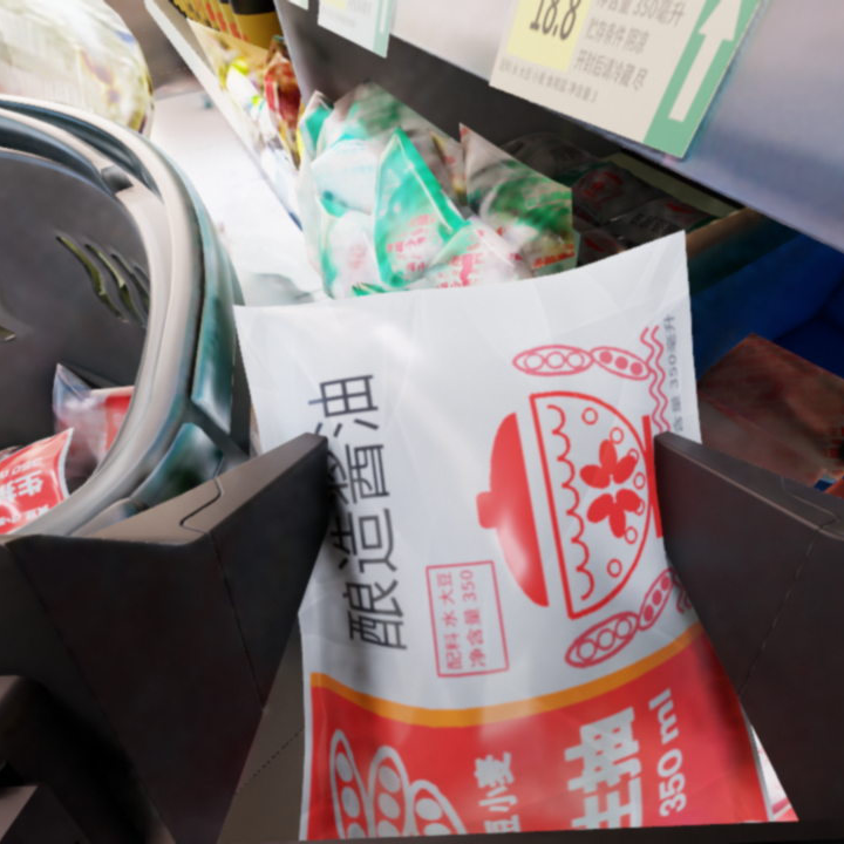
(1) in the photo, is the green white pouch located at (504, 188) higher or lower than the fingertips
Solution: higher
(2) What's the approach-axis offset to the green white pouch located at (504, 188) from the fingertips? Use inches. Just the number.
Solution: 8.8
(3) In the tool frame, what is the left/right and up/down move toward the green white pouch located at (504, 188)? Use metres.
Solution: right by 0.030 / up by 0.059
